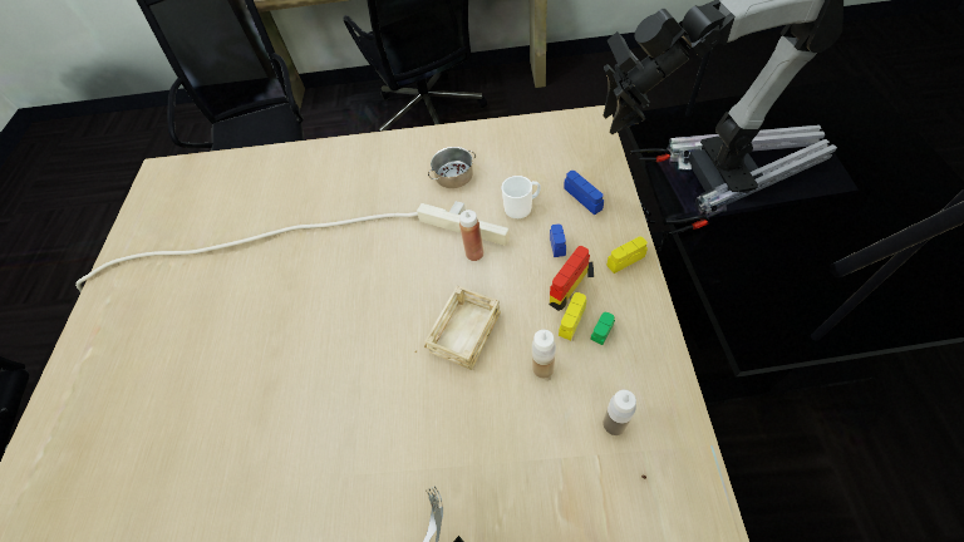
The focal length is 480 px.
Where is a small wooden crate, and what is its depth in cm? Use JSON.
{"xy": [458, 331], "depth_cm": 113.6}
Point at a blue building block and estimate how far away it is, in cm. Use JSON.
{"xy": [590, 201], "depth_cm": 127.4}
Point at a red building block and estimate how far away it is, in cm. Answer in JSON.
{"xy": [583, 254], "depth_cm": 111.4}
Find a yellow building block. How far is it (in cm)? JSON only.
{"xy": [571, 315], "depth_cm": 107.2}
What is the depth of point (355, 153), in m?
1.524
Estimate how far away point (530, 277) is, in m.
1.205
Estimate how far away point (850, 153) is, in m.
1.334
